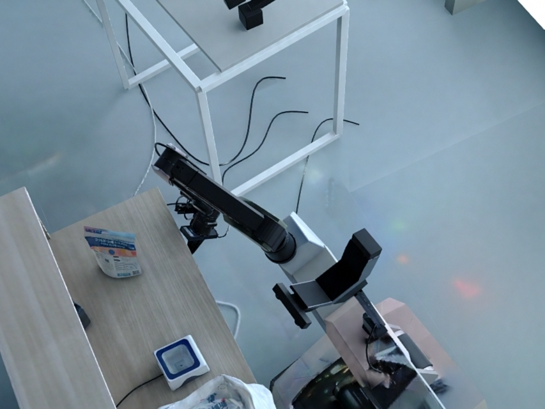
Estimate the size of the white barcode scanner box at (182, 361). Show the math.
True size ≈ 10.9 cm
Endpoints: (162, 372), (200, 352)
Size in the image = sqrt((200 - 162)^2 + (372 - 352)^2) = 43 px
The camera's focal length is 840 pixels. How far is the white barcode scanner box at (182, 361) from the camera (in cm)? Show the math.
Depth = focal length * true size / size in the image = 840 * 10.9 / 43 = 212.9 cm
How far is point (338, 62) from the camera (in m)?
2.926
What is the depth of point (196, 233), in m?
2.349
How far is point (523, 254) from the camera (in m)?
3.010
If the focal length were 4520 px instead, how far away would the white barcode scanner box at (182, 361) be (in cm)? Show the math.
Depth = focal length * true size / size in the image = 4520 * 10.9 / 43 = 1145.8 cm
